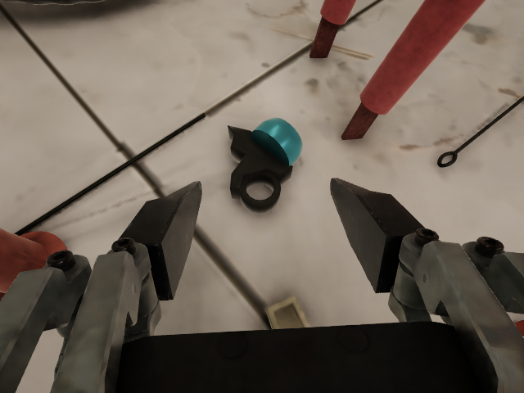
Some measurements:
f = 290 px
- hand lateral shift for point (513, 10): right 23.9 cm
- the thin black rod at (165, 138) lateral position vs fingertips: left 6.6 cm
- the thin black wire at (456, 151) L-R distance from jaws: right 13.2 cm
- lateral move to align with the teal rounded cap at (269, 151): right 0.4 cm
- in-plane offset from the gripper's centerline to point (12, 23): left 22.0 cm, up 8.2 cm
- point (490, 160) lateral displacement from the fingertips: right 15.5 cm
